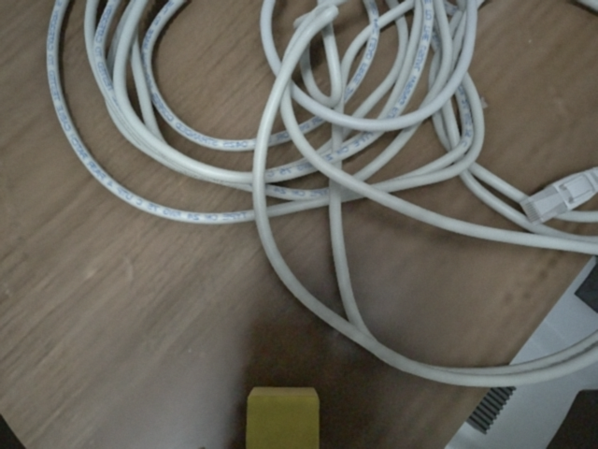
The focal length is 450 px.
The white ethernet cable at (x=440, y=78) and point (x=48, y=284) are 0.189 m apart.
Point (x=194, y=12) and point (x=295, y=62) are 0.079 m apart.
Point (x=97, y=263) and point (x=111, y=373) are 0.046 m apart.
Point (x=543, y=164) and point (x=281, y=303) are 0.134 m apart.
